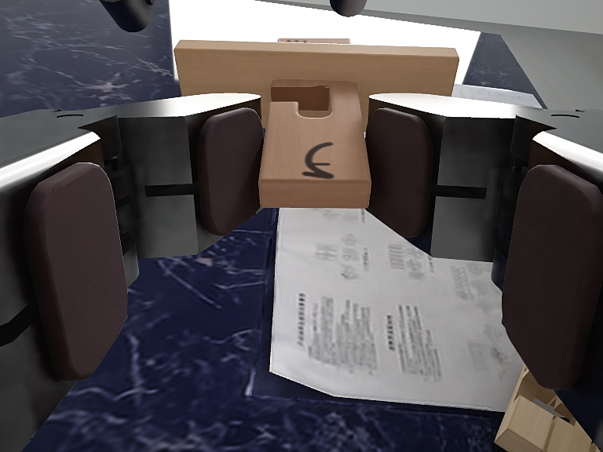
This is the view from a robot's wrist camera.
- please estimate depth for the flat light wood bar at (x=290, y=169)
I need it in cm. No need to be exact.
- approx. 12cm
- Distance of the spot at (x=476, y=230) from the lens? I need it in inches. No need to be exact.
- approx. 4in
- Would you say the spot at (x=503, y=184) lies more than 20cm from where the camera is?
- no
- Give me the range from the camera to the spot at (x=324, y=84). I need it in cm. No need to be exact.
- approx. 16cm
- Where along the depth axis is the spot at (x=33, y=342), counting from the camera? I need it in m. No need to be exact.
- approx. 0.06m
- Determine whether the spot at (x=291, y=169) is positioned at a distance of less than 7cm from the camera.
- no
